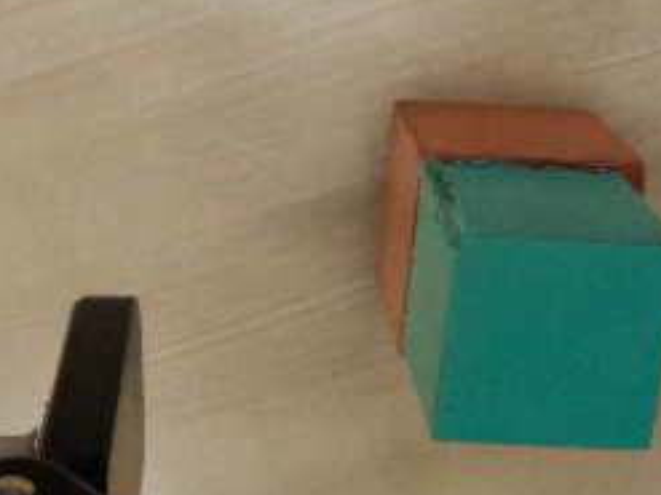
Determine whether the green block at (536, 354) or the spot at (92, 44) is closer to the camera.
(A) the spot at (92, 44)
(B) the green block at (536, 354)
B
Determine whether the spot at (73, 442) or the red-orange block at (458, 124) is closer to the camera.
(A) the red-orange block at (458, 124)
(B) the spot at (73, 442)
B
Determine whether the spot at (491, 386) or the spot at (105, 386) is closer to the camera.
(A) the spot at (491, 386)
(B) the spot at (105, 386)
B
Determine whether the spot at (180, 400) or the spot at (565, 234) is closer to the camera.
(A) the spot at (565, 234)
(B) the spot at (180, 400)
A
